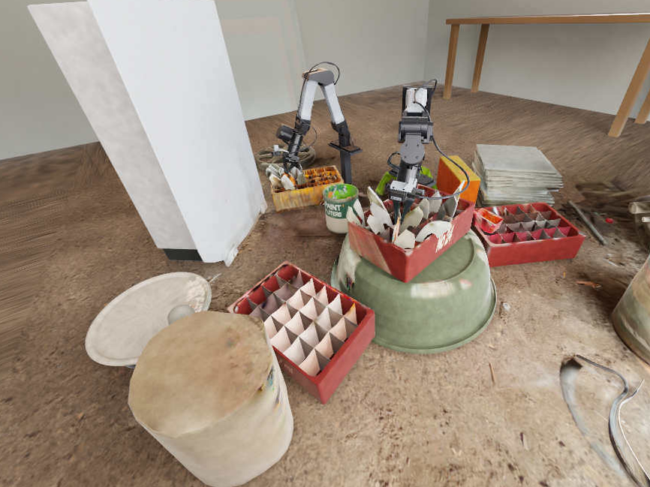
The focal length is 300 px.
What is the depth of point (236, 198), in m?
1.25
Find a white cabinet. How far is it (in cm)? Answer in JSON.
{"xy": [168, 98], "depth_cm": 85.5}
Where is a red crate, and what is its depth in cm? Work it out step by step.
Pixel: (301, 318)
Edges: (260, 281), (354, 363)
Span in the image = sqrt((354 - 260)^2 + (363 - 281)^2) = 125 px
Real span: about 38.6 cm
Distance = focal length * real span / span in the image = 300 * 38.6 / 125 = 92.6 cm
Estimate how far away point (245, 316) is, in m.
0.67
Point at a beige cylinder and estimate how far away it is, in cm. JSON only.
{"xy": [209, 426], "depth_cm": 49.4}
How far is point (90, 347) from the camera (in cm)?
80.8
